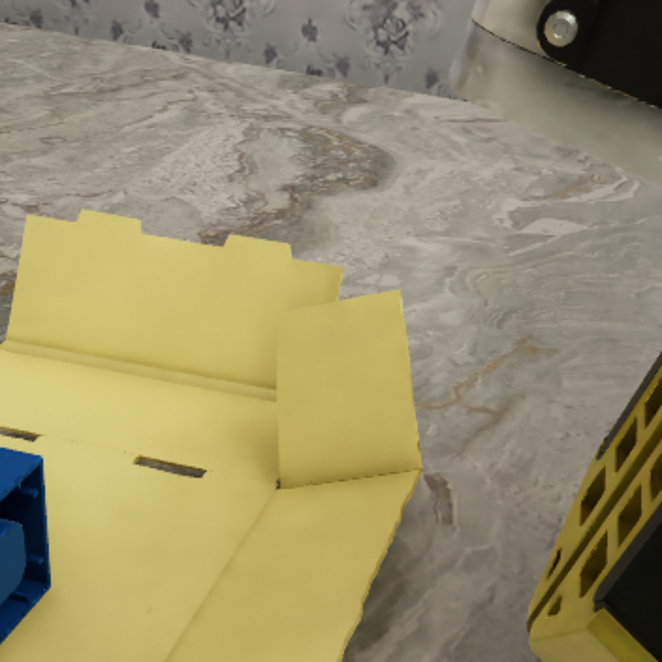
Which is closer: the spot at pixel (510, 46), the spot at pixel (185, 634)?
the spot at pixel (510, 46)
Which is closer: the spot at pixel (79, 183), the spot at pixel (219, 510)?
the spot at pixel (219, 510)
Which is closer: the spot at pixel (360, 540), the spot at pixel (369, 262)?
the spot at pixel (360, 540)
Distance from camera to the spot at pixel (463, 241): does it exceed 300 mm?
yes
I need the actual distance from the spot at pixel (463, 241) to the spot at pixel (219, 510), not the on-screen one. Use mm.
roughly 229 mm
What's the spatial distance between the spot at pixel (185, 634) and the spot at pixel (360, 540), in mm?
roughly 42 mm
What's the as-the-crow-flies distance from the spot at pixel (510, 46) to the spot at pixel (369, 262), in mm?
roughly 281 mm
